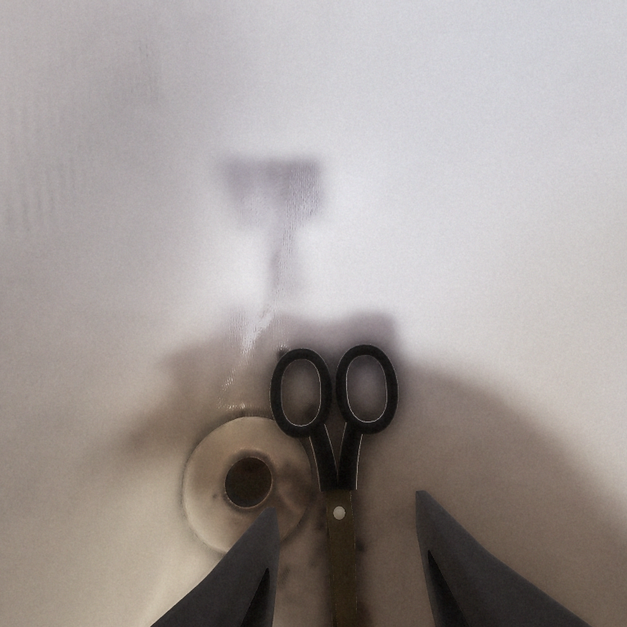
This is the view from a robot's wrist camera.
(1) The spot at (107, 500) is on the left or the right of the end effector?
Solution: Left, no doubt.
(2) Report the distance the black-handled scissors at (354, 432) lies ahead of the fingertips along the gripper's heading.
Solution: 2.2 in more.
(3) How far ahead along the tool axis is the spot at (107, 500) from the TCP?
Solution: 0.9 in along the approach axis.
(4) Which way to the spot at (132, 569) from the tool tip, left or right?
Solution: Left, judging by the image.
(5) How far across, left or right, is the black-handled scissors from the jaws?
Solution: Something like 0.2 in to the right.
(6) you're the gripper. is the spot at (187, 358) less than 1.7 in from your fingertips? Write 1 for yes and 0 for no.
Solution: 0
